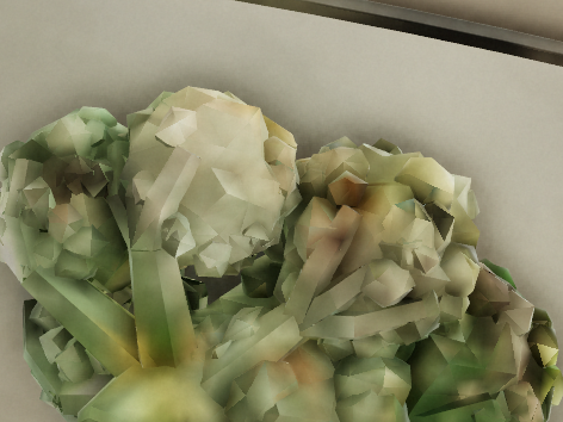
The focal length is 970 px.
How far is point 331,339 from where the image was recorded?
9.1 cm

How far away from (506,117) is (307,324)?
0.036m

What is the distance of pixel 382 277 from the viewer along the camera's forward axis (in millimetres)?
86

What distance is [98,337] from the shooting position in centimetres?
9.1

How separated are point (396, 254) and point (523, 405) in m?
0.022

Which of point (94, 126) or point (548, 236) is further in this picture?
point (548, 236)

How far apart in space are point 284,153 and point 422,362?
0.024 m

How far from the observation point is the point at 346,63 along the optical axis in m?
0.109

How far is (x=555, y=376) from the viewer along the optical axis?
100 millimetres

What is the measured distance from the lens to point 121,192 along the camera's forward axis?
3.48 inches

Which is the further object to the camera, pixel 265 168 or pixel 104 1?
pixel 104 1

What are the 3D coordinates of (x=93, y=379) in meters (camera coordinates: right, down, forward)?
(-0.018, 0.017, 0.096)

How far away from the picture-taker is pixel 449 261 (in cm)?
8.9

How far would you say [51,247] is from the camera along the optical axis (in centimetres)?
9.0

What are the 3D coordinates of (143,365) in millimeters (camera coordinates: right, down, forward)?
(-13, 14, 90)

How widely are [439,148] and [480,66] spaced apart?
0.010m
